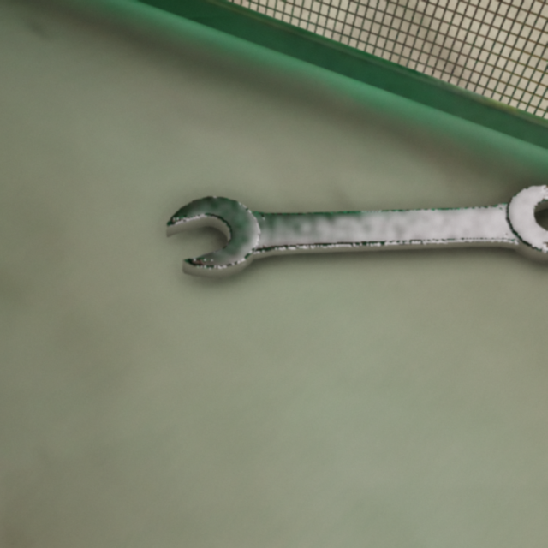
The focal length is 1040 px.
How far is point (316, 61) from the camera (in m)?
0.315
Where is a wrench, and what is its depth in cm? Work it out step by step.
Location: (485, 230)
Edge pixels: (226, 236), (540, 226)
Size in the image = sqrt((540 - 226)^2 + (236 - 226)^2) = 314 px
Real size ≈ 8.6 cm
Depth = focal length * real size / size in the image = 1040 * 8.6 / 314 = 28.5 cm
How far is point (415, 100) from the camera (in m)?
0.312
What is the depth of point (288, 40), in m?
0.312
